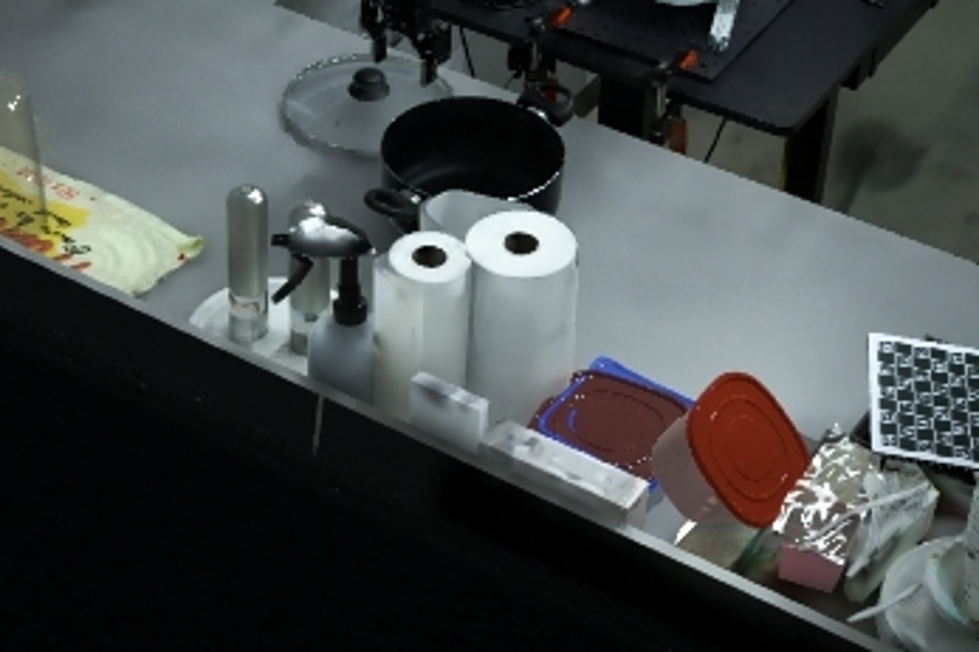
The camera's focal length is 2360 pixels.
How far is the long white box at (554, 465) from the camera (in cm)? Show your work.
True span ≈ 19.5 cm
Edge pixels: (485, 434), (645, 507)
Span in the image = √((645 - 485)² + (507 - 434)²) = 176 px
Distance = focal length × true span / span in the image = 2360 × 19.5 / 176 = 261.5 cm
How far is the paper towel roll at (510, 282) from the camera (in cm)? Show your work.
True span ≈ 24.7 cm
Edge pixels: (488, 197), (543, 403)
Span in the image = √((543 - 488)² + (403 - 197)²) = 213 px
Distance = focal length × true span / span in the image = 2360 × 24.7 / 213 = 273.7 cm
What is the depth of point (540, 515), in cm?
261.5
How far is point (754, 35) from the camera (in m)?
3.415
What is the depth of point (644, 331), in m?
2.976
